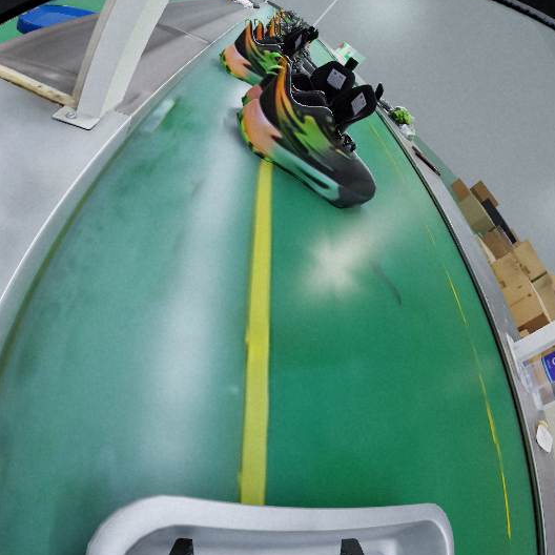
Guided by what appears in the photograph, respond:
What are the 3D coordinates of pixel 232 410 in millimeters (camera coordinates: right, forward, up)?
(-29, 201, -85)

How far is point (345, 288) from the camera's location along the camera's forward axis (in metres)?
0.36

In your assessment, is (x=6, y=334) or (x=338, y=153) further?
(x=338, y=153)

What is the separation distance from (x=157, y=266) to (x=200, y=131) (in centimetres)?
23.1

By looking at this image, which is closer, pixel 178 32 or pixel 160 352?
pixel 160 352

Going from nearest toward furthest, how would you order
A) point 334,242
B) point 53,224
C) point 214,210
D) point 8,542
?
point 8,542 → point 53,224 → point 214,210 → point 334,242

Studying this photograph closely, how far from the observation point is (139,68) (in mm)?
354

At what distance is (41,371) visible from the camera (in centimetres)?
14.4

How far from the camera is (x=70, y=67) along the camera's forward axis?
0.28 meters

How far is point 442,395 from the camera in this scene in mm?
370

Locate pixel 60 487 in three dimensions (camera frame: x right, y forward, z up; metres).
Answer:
(-0.108, 0.115, -0.099)

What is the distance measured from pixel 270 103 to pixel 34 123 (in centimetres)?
27.3

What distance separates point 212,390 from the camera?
7.93 inches

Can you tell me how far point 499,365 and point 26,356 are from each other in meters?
0.79

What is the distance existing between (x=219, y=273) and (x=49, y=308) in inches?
5.26

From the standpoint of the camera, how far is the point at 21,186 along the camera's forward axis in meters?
0.17

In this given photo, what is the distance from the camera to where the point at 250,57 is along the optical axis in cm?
57.2
